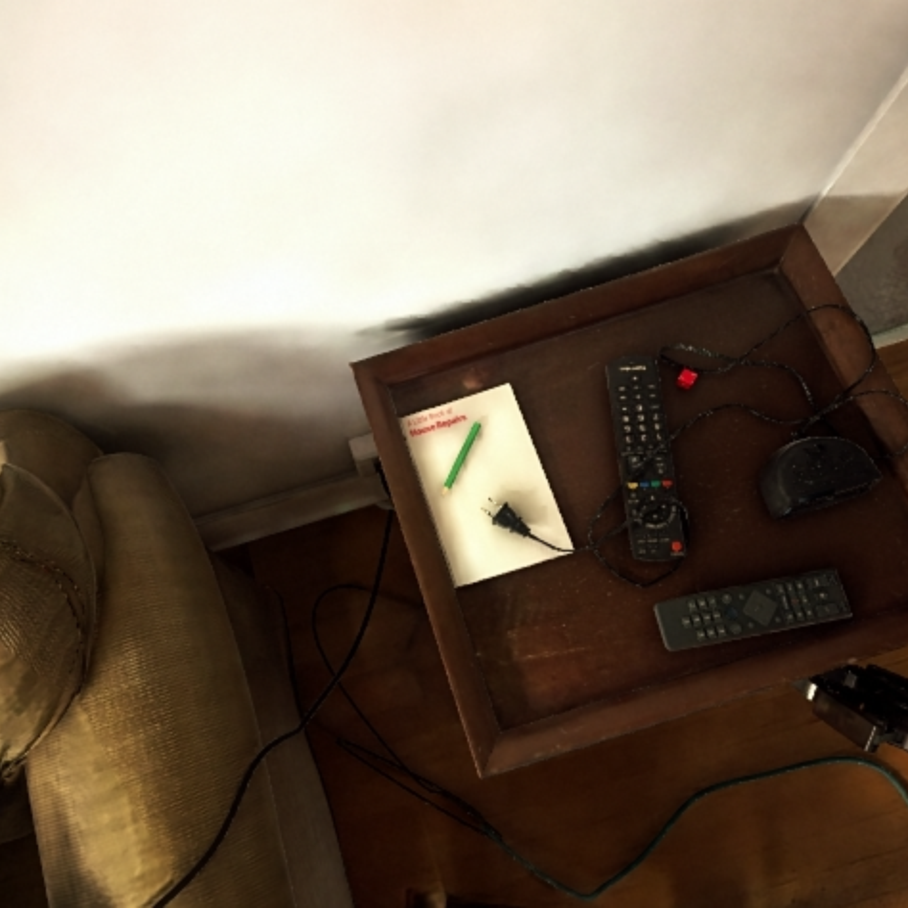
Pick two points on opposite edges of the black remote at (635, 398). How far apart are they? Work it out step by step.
Real span ≈ 11.1 cm
Opposite edges: (630, 354), (644, 459)
Apparent span = √((644 - 630)² + (459 - 354)²) = 106 px
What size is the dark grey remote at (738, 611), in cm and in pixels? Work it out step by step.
Real span ≈ 17.3 cm
Opposite edges: (659, 627), (842, 591)
Apparent span = √((842 - 659)² + (627 - 591)²) = 187 px
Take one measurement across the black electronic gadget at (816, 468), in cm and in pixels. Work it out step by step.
Real span ≈ 6.9 cm
Opposite edges: (806, 438), (829, 505)
Apparent span = √((829 - 806)² + (505 - 438)²) = 71 px
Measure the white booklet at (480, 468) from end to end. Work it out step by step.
Real span ≈ 18.6 cm
Opposite edges: (458, 400), (514, 570)
Apparent span = √((514 - 458)² + (570 - 400)²) = 179 px
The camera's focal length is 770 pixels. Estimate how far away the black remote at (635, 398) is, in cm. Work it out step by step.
Depth = focal length · real span / apparent span = 770 · 11.1 / 106 = 80.6 cm
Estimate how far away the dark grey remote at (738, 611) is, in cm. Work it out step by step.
Depth = focal length · real span / apparent span = 770 · 17.3 / 187 = 71.2 cm
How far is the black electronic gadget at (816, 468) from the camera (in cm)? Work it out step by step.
Depth = focal length · real span / apparent span = 770 · 6.9 / 71 = 74.8 cm
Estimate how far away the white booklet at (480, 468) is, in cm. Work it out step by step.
Depth = focal length · real span / apparent span = 770 · 18.6 / 179 = 80.0 cm
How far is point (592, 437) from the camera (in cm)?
80.1
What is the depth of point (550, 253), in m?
0.813
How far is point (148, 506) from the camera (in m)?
0.817
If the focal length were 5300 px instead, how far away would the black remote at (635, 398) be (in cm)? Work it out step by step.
Depth = focal length · real span / apparent span = 5300 · 11.1 / 106 = 555.0 cm
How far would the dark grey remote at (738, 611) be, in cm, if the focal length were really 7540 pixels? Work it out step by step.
Depth = focal length · real span / apparent span = 7540 · 17.3 / 187 = 697.6 cm
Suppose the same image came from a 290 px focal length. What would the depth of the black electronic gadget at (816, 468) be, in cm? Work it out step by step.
Depth = focal length · real span / apparent span = 290 · 6.9 / 71 = 28.2 cm
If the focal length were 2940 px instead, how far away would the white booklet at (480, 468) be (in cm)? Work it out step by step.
Depth = focal length · real span / apparent span = 2940 · 18.6 / 179 = 305.5 cm
